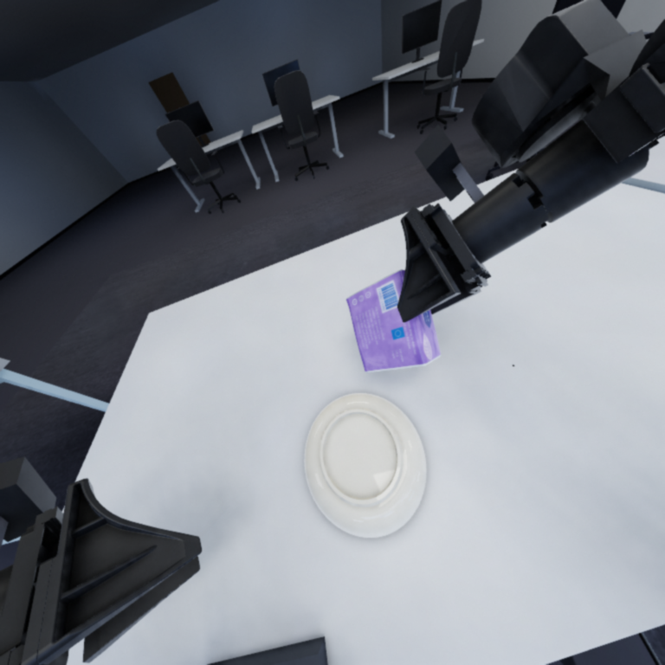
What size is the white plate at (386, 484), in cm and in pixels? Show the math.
Actual size ≈ 16.7 cm
Edges: (304, 465), (425, 465)
Apparent size = 425 − 304 = 121 px
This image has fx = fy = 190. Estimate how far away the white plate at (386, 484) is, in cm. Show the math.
Distance from the camera = focal length × actual size ÷ apparent size = 190 × 16.7 ÷ 121 = 26.2 cm
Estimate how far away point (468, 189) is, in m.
0.199
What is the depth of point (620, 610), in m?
0.180
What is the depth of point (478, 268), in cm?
18.5
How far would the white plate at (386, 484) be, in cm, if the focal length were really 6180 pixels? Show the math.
Distance from the camera = focal length × actual size ÷ apparent size = 6180 × 16.7 ÷ 121 = 852.9 cm
